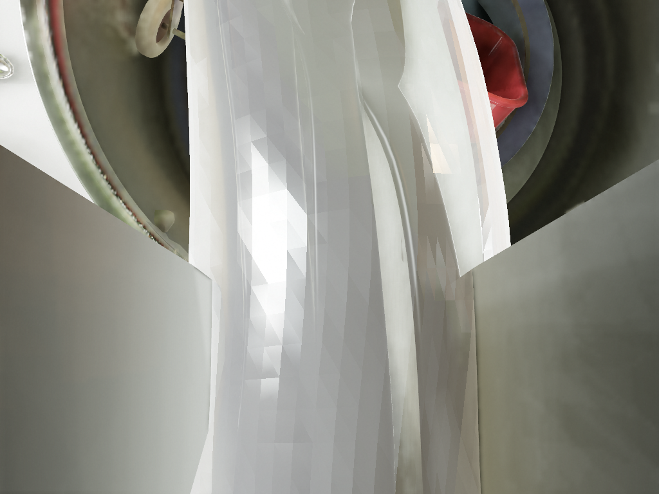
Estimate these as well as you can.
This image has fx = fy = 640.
[request] Please estimate how far pixel (x=7, y=42) lies from pixel (x=146, y=411).
(A) 22.7 centimeters
(B) 8.1 centimeters
(C) 13.5 centimeters
(D) 4.8 centimeters
[reply] (A) 22.7 centimeters
[request] For this photo, is pixel (x=125, y=97) or pixel (x=7, y=42) closer to the camera?
(A) pixel (x=125, y=97)
(B) pixel (x=7, y=42)
[reply] (A) pixel (x=125, y=97)
[request] Is the camera closer to pixel (x=129, y=66) than to pixel (x=78, y=148)?
(A) Yes
(B) No
[reply] (B) No
[request] Quick sanity check: pixel (x=146, y=411) more than 3.2 centimeters out from the camera?
(A) No
(B) Yes
[reply] (B) Yes
